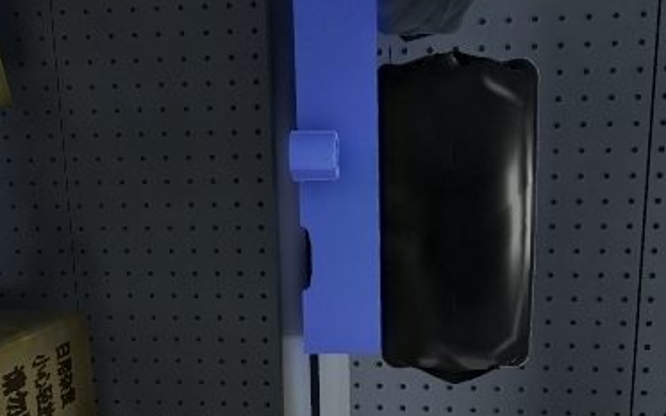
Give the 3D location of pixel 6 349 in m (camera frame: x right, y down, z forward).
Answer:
(-0.250, 0.111, 0.366)

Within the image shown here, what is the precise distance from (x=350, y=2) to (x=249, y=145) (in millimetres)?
338

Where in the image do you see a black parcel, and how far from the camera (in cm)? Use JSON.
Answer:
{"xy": [431, 266], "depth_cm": 17.4}

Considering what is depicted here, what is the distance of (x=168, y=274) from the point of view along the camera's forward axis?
51.7cm

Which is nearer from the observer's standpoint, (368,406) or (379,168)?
(379,168)

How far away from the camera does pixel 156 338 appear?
0.523m

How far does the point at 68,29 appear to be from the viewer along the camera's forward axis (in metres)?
0.513

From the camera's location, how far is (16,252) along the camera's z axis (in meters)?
0.535

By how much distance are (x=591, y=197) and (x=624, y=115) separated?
8.4 centimetres

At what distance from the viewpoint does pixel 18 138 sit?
52.7 centimetres

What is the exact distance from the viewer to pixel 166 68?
503mm

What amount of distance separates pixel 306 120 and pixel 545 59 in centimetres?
37.1

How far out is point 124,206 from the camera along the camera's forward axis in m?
0.518

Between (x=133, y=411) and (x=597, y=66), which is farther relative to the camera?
(x=133, y=411)

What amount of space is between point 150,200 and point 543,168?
0.412m

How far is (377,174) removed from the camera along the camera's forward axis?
0.173 m

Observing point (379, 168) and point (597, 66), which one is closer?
point (379, 168)

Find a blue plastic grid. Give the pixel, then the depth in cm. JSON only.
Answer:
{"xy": [338, 307], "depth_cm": 17.6}

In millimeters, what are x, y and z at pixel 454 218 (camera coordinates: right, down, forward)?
(46, 5, 171)
